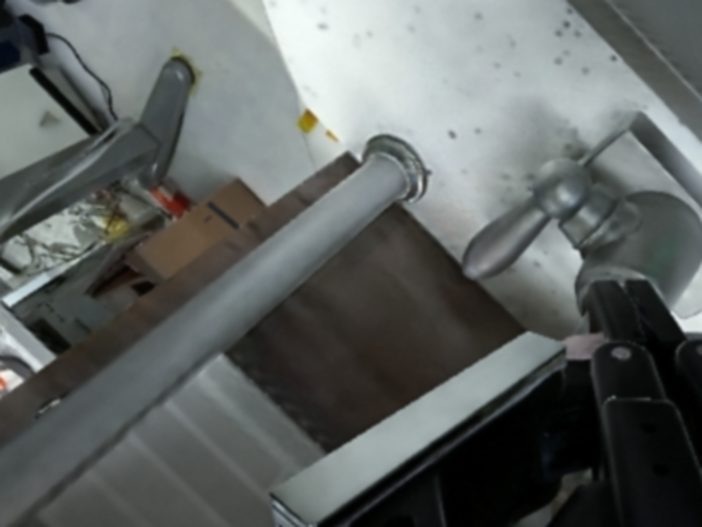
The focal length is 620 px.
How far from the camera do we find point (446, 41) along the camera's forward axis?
0.288 m

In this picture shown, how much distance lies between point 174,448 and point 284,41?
0.224 metres

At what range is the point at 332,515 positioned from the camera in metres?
0.084

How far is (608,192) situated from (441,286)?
0.147 metres

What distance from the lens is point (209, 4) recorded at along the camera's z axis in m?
1.279

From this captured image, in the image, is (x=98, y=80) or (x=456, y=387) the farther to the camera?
(x=98, y=80)

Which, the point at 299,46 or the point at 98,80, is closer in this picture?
the point at 299,46

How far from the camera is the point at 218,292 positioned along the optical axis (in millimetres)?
285

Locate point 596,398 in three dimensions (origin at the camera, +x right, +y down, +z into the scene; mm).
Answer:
(46, 26, 112)

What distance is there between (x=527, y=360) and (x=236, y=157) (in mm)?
1494

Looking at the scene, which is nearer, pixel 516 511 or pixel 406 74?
pixel 516 511

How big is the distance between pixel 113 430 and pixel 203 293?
62 mm

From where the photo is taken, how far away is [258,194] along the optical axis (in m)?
1.585

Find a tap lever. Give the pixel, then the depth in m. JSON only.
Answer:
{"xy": [590, 203], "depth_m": 0.230}

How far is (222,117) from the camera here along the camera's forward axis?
148.6 centimetres

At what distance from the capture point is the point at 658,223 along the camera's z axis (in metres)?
0.225

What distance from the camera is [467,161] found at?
1.066ft

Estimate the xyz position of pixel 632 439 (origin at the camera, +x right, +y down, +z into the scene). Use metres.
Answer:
(0.041, 0.026, 0.085)
